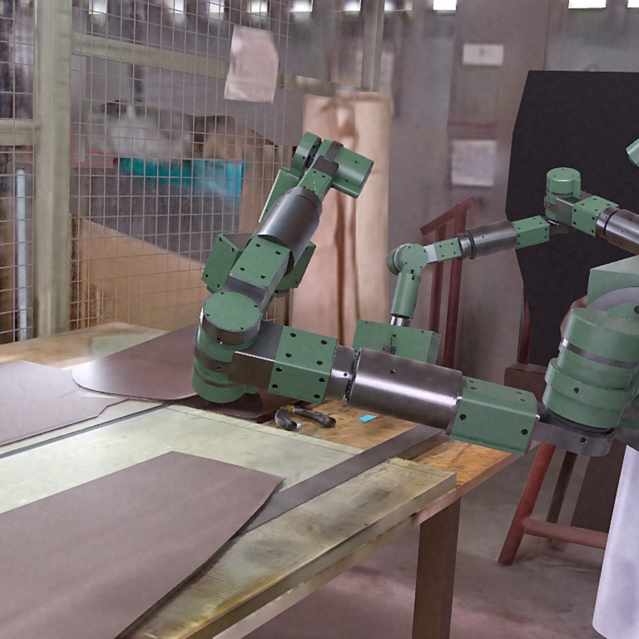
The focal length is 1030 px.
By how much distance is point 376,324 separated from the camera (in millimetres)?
1907

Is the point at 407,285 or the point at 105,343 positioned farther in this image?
the point at 105,343

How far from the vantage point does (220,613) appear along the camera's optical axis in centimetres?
109.3

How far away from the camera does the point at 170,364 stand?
218.2cm

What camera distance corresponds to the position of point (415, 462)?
164.1 cm

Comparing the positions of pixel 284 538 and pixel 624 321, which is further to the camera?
pixel 284 538

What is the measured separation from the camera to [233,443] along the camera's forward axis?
5.519 ft

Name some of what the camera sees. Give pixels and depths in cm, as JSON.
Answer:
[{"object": "long flat grey strip", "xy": [394, 448], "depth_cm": 169.5}, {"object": "large brown leather sheet", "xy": [42, 388], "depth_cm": 193.7}, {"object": "rolled brown leather", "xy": [136, 372], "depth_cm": 209.2}, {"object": "black-handled pliers", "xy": [279, 418], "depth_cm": 184.9}]

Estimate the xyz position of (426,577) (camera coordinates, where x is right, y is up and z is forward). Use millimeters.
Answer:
(213, -513, 2052)

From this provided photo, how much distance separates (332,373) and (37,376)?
3.581ft

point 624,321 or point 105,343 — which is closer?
point 624,321

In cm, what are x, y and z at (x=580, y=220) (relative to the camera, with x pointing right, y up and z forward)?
(49.2, 18.6, 194.3)

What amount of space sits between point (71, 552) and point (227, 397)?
10.93 inches

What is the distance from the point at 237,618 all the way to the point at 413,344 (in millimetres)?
839

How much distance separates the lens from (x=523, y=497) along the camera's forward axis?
10.261 feet

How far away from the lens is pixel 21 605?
1.06m

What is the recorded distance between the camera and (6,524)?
1.28m

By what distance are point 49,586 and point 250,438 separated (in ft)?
2.08
